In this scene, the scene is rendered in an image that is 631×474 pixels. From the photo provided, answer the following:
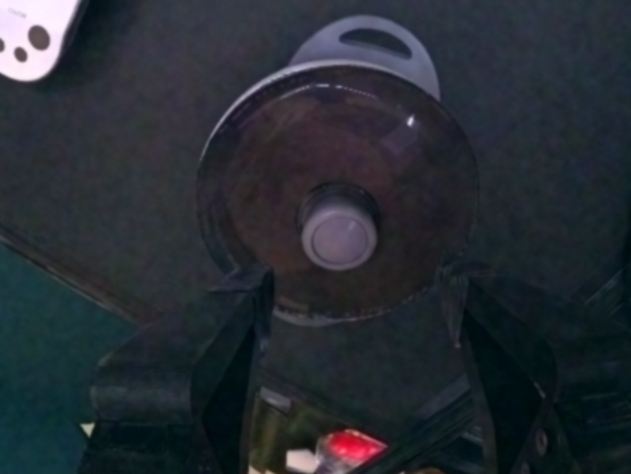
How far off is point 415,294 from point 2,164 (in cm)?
24.6

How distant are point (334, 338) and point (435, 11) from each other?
209mm

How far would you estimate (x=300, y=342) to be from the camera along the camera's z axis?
1.004ft

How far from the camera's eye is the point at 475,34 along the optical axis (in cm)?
20.2

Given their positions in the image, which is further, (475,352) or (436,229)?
(436,229)

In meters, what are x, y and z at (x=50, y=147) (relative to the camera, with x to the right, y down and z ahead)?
(-0.150, -0.051, 0.232)

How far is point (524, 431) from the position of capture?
9.8 cm

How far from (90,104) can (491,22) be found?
0.207 meters

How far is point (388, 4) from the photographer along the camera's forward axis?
0.644ft

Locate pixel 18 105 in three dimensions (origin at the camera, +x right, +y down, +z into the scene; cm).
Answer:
(-16.7, -7.4, 21.8)

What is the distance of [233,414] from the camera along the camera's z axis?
4.24 inches

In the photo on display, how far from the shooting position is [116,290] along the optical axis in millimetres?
285

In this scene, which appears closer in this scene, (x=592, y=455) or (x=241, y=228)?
(x=592, y=455)

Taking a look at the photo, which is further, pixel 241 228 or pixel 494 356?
pixel 241 228

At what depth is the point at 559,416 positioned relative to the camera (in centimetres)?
6.8

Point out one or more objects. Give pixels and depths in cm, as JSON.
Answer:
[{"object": "white pot", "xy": [412, 70], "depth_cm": 16.7}, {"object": "pot lid", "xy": [362, 245], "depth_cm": 16.6}]

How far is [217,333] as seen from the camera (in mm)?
90

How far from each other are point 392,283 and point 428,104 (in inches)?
3.01
